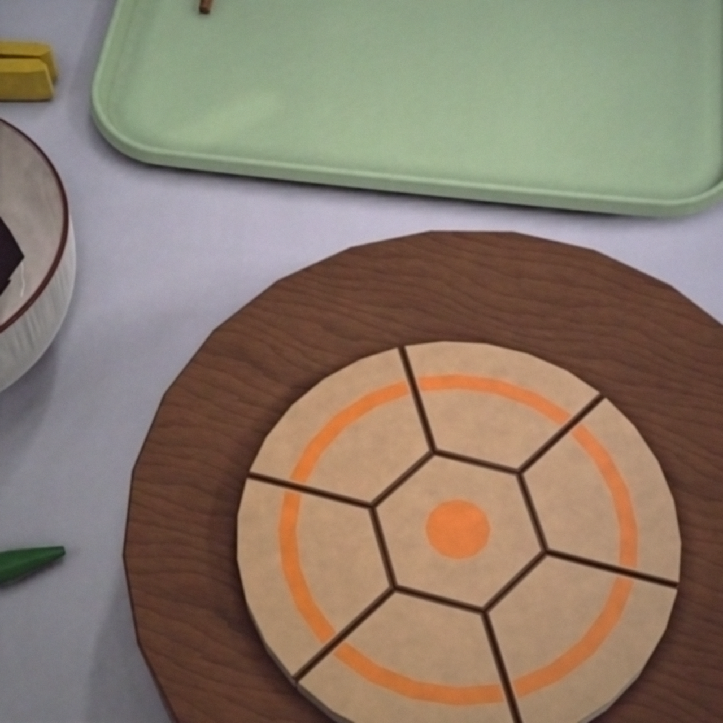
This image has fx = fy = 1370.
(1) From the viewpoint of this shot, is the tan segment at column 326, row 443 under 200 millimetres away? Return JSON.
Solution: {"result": false}
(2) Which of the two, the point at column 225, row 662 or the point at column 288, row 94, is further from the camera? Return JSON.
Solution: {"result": "point at column 288, row 94"}
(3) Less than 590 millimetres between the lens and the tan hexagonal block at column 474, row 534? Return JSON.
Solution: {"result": true}
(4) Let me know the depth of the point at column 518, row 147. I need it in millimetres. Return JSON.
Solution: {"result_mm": 548}
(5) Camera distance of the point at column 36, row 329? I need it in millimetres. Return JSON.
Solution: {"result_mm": 449}
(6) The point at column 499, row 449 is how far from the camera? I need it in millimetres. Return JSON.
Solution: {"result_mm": 402}
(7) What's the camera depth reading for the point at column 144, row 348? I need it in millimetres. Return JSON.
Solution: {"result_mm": 504}
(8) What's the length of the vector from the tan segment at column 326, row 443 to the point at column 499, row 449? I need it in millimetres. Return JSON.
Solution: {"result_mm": 51}
